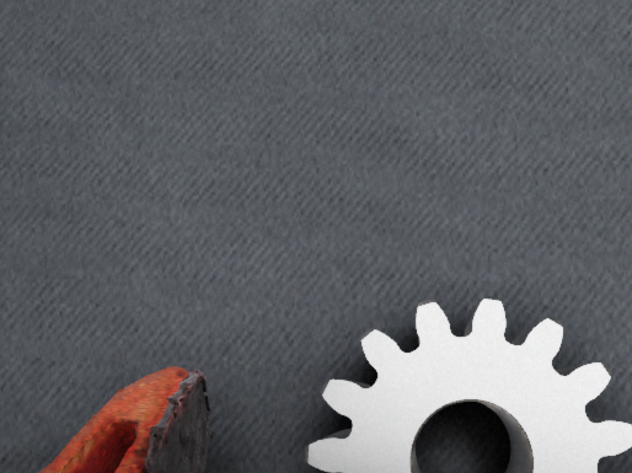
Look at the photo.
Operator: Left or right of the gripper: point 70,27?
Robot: Relative to my fingers, point 70,27 is on my left.
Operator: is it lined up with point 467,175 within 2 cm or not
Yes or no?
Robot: Yes
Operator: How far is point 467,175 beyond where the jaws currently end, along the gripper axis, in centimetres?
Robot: The approach-axis offset between the TCP and point 467,175 is 4.8 cm.
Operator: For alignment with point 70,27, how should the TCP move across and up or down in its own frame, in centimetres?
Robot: The in-plane displacement from the gripper axis to point 70,27 amounts to 7.1 cm left and 2.9 cm up.
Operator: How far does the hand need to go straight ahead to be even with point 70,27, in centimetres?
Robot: Only counting the approach direction, point 70,27 is forward of the fingertip plane by 6.6 cm.
